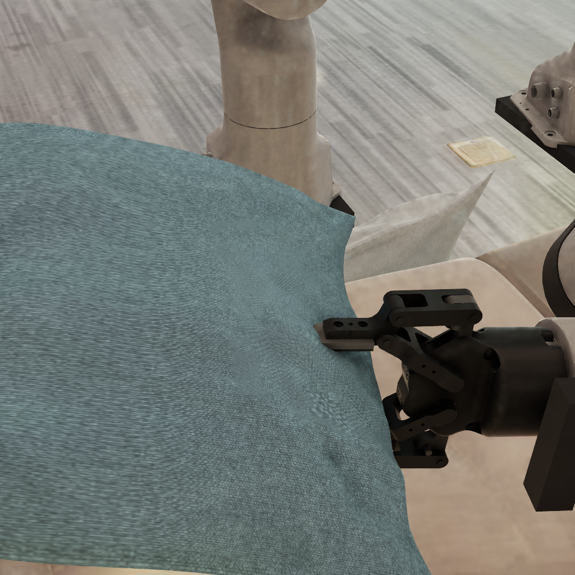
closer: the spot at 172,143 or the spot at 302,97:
The spot at 302,97.
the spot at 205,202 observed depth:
68 centimetres.
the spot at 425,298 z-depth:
60 centimetres.
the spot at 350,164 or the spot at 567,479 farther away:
The spot at 350,164.
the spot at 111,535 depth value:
51 centimetres.
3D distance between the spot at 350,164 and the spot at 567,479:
162 centimetres.
